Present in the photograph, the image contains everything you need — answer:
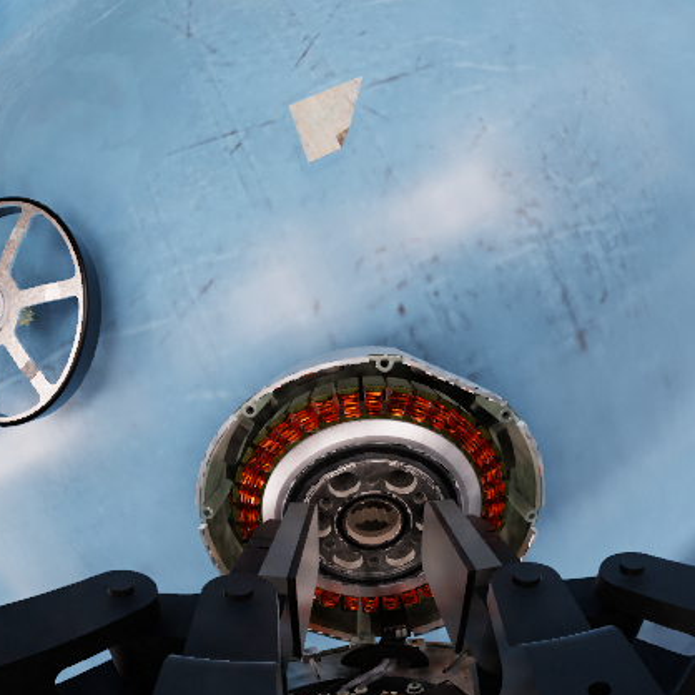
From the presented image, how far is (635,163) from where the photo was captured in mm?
113

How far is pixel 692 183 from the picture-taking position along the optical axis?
0.371 ft

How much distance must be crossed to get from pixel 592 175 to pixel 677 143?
0.225 feet

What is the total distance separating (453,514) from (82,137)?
0.620 ft

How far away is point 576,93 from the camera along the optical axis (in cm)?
11.0

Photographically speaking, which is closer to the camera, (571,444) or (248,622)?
(248,622)

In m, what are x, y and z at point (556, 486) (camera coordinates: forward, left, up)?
(0.128, -0.082, -0.058)

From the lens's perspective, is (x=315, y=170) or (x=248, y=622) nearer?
(x=248, y=622)

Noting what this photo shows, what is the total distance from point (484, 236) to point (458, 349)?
0.039 metres

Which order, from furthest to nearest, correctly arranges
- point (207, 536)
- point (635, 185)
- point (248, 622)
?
point (635, 185), point (207, 536), point (248, 622)

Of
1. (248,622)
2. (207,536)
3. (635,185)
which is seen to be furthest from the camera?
(635,185)

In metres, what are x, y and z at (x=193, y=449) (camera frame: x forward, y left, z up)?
(0.127, 0.055, -0.039)

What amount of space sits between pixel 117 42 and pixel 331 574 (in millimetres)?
228

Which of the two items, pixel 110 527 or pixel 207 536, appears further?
pixel 110 527

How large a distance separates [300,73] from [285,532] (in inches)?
5.68

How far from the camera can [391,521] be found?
108mm

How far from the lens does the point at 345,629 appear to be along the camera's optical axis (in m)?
0.101

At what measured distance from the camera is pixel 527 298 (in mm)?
120

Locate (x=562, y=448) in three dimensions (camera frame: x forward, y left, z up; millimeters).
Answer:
(126, -82, -42)

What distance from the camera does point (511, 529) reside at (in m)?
0.105

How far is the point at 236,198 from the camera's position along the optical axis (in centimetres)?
11.6

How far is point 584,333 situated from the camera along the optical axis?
0.121 meters

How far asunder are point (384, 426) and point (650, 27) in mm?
249
